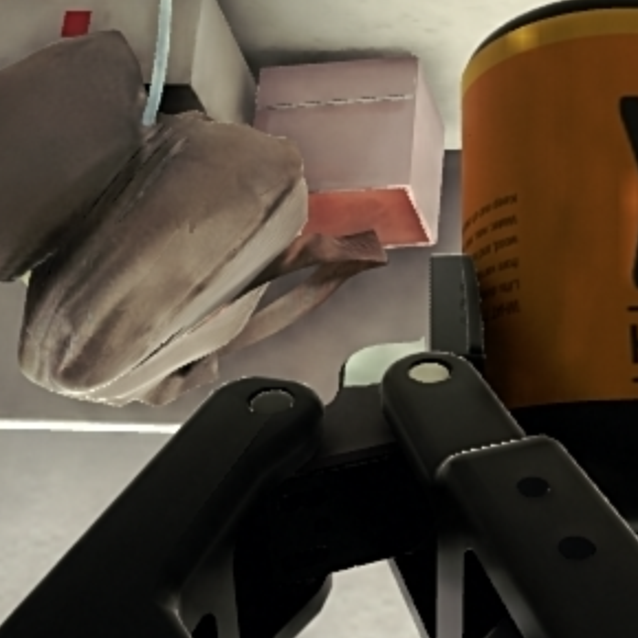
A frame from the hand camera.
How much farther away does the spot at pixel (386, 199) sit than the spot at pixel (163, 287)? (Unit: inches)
6.6 inches

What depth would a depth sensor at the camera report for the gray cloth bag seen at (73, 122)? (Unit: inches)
13.8 inches

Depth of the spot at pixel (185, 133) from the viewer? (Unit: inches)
13.8 inches

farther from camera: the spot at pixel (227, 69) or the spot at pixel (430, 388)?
The spot at pixel (227, 69)

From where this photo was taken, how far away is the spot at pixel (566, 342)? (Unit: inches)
5.5 inches

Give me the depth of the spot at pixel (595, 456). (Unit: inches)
5.3 inches

